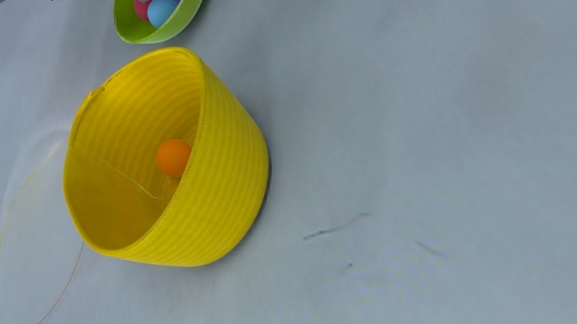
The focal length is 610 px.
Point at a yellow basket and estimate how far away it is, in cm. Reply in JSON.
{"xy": [166, 100], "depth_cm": 63.6}
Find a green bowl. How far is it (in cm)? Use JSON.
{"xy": [123, 6], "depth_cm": 77.2}
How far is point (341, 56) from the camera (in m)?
0.56
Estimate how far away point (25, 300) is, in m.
0.80
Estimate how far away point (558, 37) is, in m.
0.44
